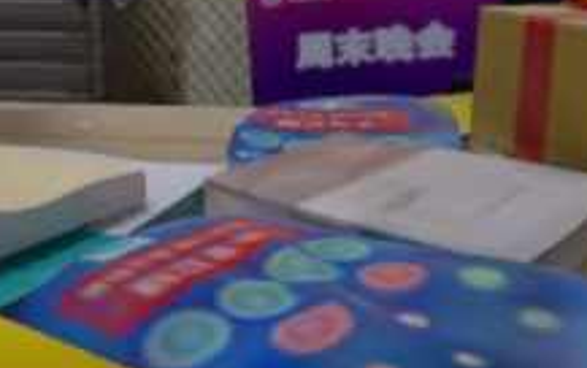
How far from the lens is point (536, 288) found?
33.7cm

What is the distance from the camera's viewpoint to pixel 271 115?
0.698 meters

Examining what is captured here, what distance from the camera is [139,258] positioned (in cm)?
36.2

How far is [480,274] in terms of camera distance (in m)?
0.345

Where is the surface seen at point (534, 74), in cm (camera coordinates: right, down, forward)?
(17.2, -7.9, 57.3)

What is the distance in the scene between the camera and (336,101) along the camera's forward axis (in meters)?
0.751

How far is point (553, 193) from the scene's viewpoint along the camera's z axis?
0.464 metres

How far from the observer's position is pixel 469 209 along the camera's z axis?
44.6cm

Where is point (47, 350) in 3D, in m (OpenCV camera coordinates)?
(-0.092, 0.062, 0.283)

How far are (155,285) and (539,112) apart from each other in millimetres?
345

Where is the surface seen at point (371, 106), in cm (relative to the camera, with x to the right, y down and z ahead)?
(7.1, -7.1, 72.1)

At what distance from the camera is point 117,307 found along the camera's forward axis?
32.2cm

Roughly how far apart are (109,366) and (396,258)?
0.153 metres

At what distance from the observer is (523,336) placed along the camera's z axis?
305 mm

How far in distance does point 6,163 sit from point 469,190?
28.2 centimetres

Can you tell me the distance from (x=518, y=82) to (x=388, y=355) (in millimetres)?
375
